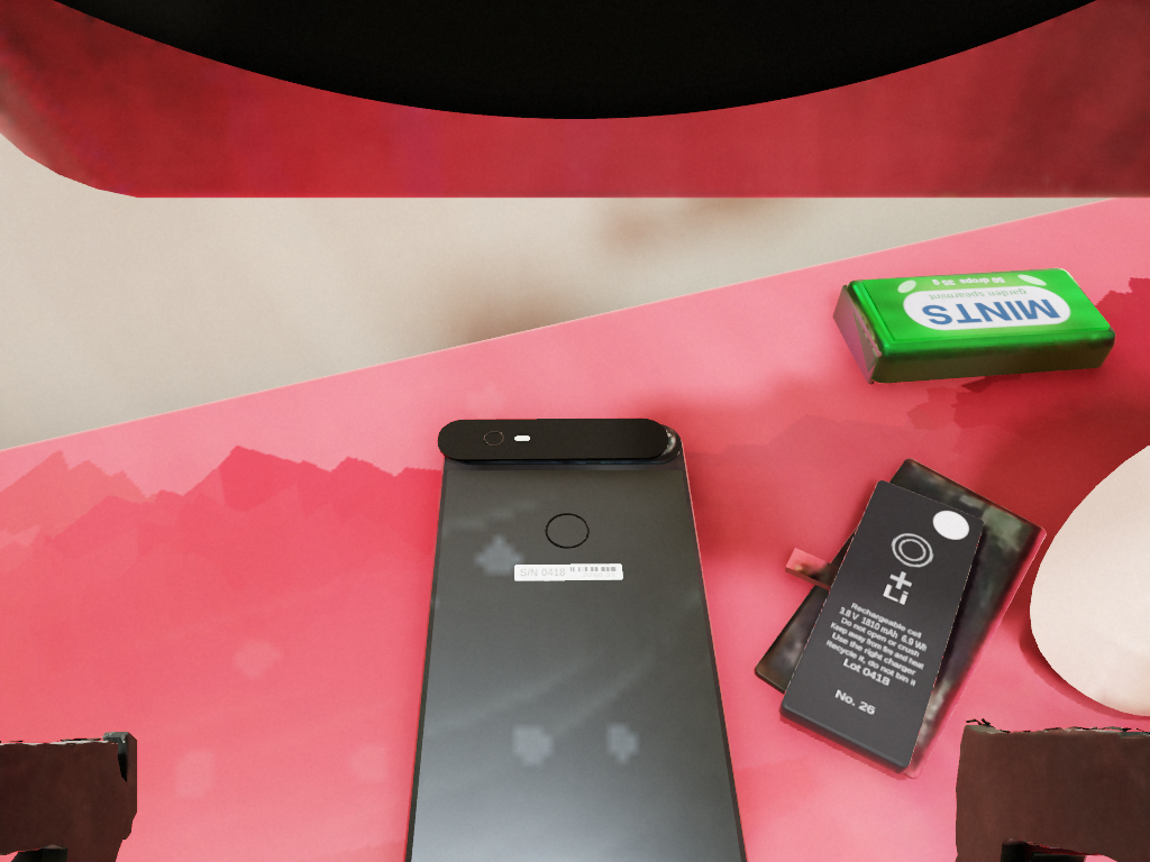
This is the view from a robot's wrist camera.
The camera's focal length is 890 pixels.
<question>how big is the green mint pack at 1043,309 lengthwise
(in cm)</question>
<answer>roughly 9cm</answer>
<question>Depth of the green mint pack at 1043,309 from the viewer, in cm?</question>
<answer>roughly 32cm</answer>
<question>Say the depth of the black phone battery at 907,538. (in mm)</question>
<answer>roughly 262mm</answer>
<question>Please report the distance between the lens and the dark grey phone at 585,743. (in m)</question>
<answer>roughly 0.21m</answer>
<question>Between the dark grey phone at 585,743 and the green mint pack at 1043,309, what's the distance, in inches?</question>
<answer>roughly 9in</answer>
